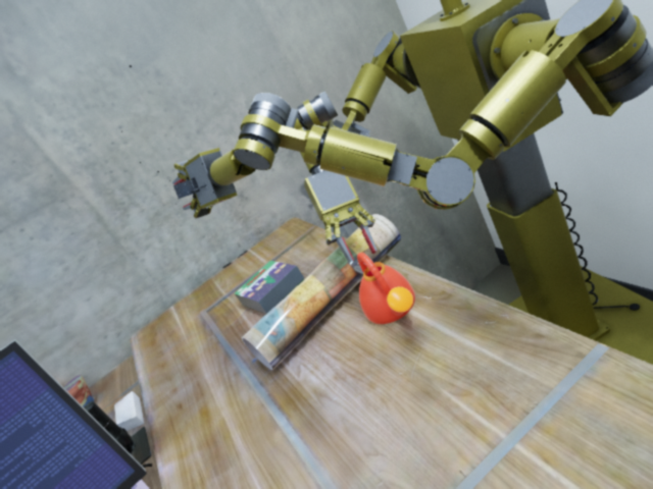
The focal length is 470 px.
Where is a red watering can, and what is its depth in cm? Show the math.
Pixel: (387, 291)
Endpoints: (380, 261), (392, 321)
Size in the image = √((392 − 380)² + (321 − 261)²) = 61 px
True size ≈ 13.5 cm
Distance from the camera = focal length × true size / size in the image = 470 × 13.5 / 61 = 104.0 cm
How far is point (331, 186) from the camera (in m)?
1.043
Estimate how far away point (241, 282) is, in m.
1.574
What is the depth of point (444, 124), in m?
1.264
